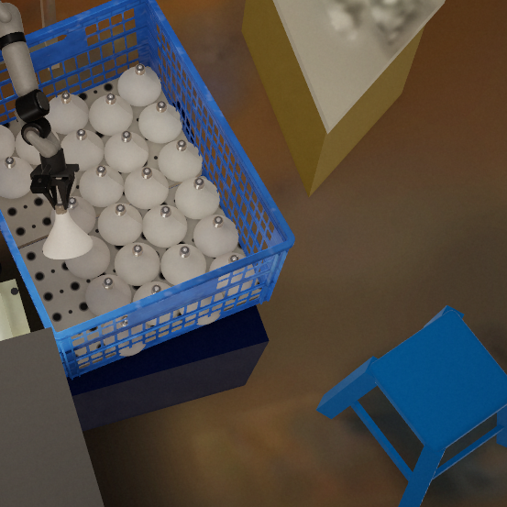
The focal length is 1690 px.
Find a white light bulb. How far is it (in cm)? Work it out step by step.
Position in the image: (147, 185)
Edges: (123, 187), (168, 187)
Size in the image = 168 - 123 = 45 px
Physical size ~ 12.1 cm
Depth = focal length * physical size / size in the image = 1690 * 12.1 / 45 = 454.4 cm
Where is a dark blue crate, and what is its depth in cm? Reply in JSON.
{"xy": [112, 387], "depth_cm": 441.6}
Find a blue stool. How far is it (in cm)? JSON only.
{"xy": [431, 401], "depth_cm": 441.4}
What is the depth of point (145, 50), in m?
4.62
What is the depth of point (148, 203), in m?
4.53
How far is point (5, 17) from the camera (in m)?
3.88
